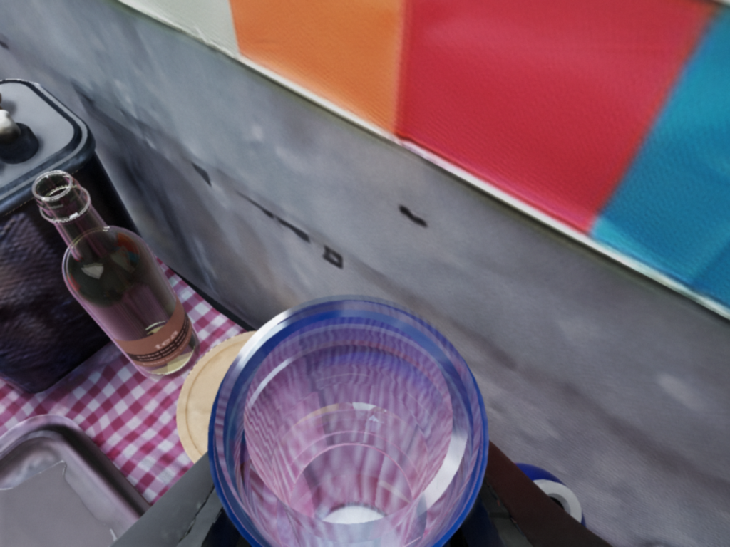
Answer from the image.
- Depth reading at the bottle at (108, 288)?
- approximately 429 millimeters
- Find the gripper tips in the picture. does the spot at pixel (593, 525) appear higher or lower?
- lower
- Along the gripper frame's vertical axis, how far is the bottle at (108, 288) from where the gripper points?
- down by 136 millimeters
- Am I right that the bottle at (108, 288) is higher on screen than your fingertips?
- yes
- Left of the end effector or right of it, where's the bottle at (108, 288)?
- left
